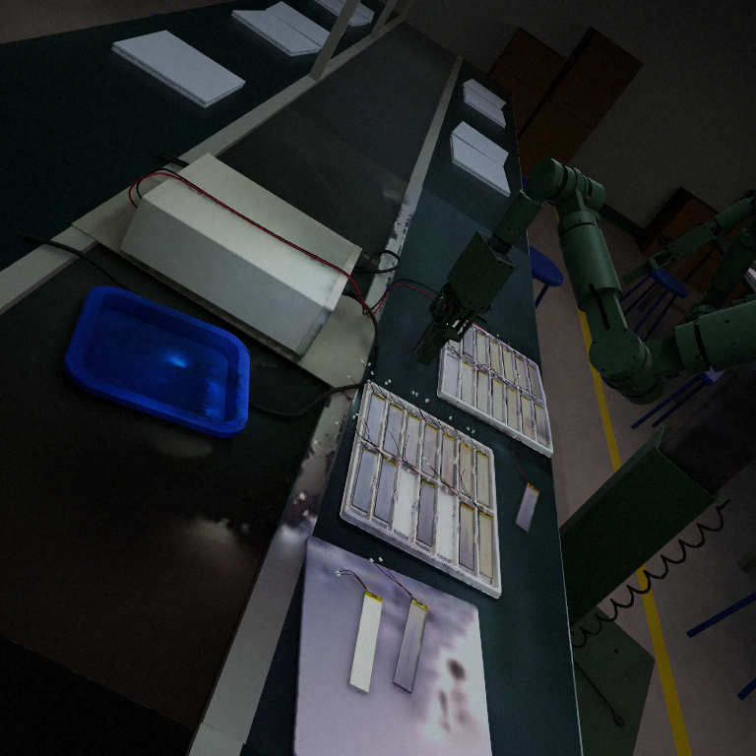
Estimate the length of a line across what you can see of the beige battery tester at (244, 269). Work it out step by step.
True size ≈ 31.8 cm
Edges: (137, 206), (328, 318)
Apparent size = √((328 - 137)² + (318 - 206)²) = 221 px
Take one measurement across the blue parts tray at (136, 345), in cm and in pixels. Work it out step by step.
True size ≈ 23.5 cm
Edges: (75, 329), (248, 394)
Apparent size = √((248 - 75)² + (394 - 329)²) = 185 px
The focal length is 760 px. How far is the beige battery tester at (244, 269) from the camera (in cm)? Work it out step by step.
Distance = focal length × true size / apparent size = 760 × 31.8 / 221 = 109.4 cm
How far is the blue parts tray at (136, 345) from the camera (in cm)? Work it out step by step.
Distance = focal length × true size / apparent size = 760 × 23.5 / 185 = 96.5 cm
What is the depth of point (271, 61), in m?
2.42
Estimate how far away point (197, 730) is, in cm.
66.2
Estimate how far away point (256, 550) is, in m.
0.87
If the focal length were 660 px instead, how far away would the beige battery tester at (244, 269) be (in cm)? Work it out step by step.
Distance = focal length × true size / apparent size = 660 × 31.8 / 221 = 95.0 cm
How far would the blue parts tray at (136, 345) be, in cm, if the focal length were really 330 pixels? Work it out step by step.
Distance = focal length × true size / apparent size = 330 × 23.5 / 185 = 41.9 cm
